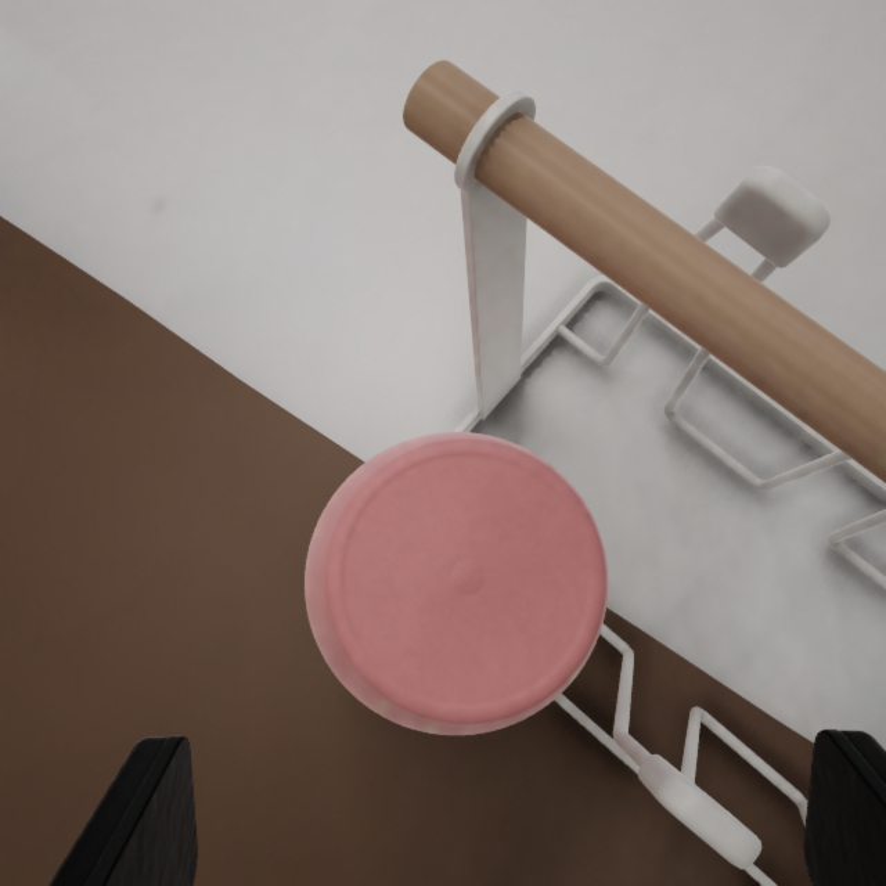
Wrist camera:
Query: If the gripper were to line up with the white cup rack at (726, 338), would it shift left or right? Answer in a sentence.
Result: Relative to the gripper, the white cup rack at (726, 338) is on the right.
Query: In the picture from the camera on the wrist, what's the up/down difference between the pink cup at (464, 594) and the gripper's direction line? Use centimeters. Answer in a sentence.
Result: From the hand camera's perspective, the pink cup at (464, 594) is offset from the gripper centerline by 0.8 centimetres up.
Query: Identify whether the spot at (636, 62) is left or right of the gripper in the image. Answer in a sentence.
Result: In the photo, the spot at (636, 62) is found to the right of the gripper.
Query: The pink cup at (464, 594): how far in front of the fingers, along the direction the hand points? Use centimeters. Answer in a sentence.
Result: The pink cup at (464, 594) lies ahead of the gripper tips, along the gripper axis, by 3.8 centimetres.
Query: Gripper-frame vertical error to the spot at (636, 62)? Use centimeters. Answer in a sentence.
Result: To line the gripper up with the spot at (636, 62) in its own frame, it must move 14.7 centimetres up.
Query: Give the straight-line distance between the spot at (615, 230) and the tool tip. Use centimeters. Answer in a sentence.
Result: From the end effector fingertips to the spot at (615, 230) it is 8.9 centimetres.
Query: Moving forward 1.4 centimetres along where it's aimed, does the hand stay short of the white cup rack at (726, 338)? Answer yes or no.
Result: yes
